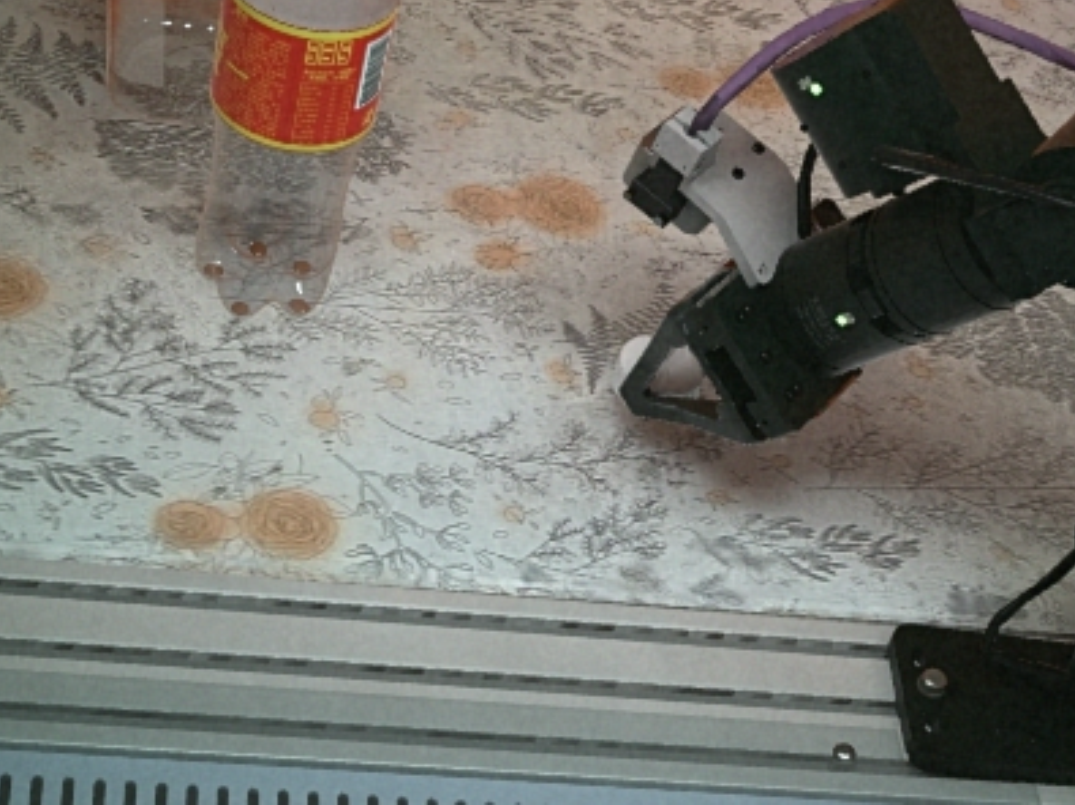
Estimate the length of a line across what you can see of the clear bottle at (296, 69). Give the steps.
Actual size ≈ 7.0 cm
Edges: (214, 59), (383, 81)
Size in pixels = sqrt((383 - 214)^2 + (81 - 59)^2) = 170 px
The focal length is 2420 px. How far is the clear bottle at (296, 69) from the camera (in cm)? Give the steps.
Distance = focal length * actual size / size in pixels = 2420 * 7.0 / 170 = 99.6 cm
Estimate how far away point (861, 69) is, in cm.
90.4
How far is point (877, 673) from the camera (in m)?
0.995
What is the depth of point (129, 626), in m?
0.926
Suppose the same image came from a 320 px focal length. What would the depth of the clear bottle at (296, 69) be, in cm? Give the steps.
Distance = focal length * actual size / size in pixels = 320 * 7.0 / 170 = 13.2 cm
